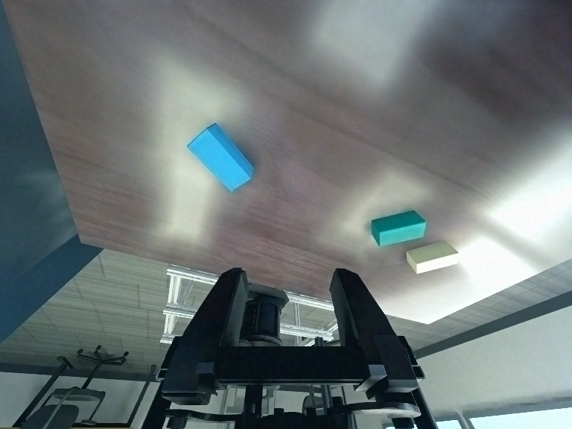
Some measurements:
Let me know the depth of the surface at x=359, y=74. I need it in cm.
Somewhere near 15.7 centimetres.
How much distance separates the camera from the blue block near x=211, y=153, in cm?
16.7 centimetres.
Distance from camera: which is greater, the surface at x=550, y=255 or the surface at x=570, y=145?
The surface at x=550, y=255 is the more distant one.
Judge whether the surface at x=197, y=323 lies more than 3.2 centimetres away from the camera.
yes
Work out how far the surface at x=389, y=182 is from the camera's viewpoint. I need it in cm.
I'd say 22.1 centimetres.
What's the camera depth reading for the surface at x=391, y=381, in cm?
Looks like 5.7 centimetres.
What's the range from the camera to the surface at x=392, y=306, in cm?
41.8 centimetres, roughly.
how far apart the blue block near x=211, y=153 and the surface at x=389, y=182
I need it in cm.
Looks like 21.2 centimetres.
